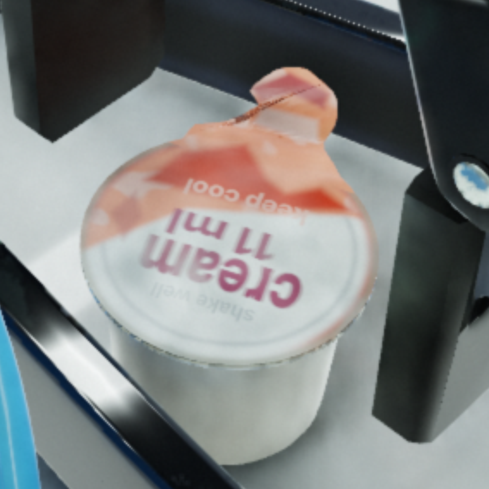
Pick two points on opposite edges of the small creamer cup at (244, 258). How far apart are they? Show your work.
Actual size: about 3.5 cm
Edges: (172, 141), (323, 388)
Apparent size = sqrt((323 - 172)^2 + (388 - 141)^2) = 289 px
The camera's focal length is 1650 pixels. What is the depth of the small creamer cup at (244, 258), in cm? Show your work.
Distance from the camera = focal length * actual size / apparent size = 1650 * 3.5 / 289 = 20.0 cm
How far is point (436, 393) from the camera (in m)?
0.16
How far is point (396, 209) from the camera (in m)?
0.23
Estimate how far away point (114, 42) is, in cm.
20.0
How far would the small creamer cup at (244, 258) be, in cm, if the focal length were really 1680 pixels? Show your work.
Distance from the camera = focal length * actual size / apparent size = 1680 * 3.5 / 289 = 20.3 cm
